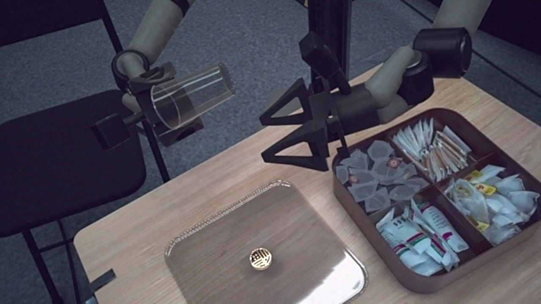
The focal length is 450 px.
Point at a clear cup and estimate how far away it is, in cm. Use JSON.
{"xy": [212, 85], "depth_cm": 56.4}
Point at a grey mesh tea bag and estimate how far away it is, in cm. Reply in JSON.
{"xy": [369, 189], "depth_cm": 70.6}
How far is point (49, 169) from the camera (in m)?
1.110
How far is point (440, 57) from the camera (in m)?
0.552
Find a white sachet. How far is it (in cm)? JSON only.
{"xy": [437, 252], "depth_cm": 63.9}
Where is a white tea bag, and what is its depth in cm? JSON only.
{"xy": [494, 202], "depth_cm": 67.2}
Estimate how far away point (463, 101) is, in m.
0.882
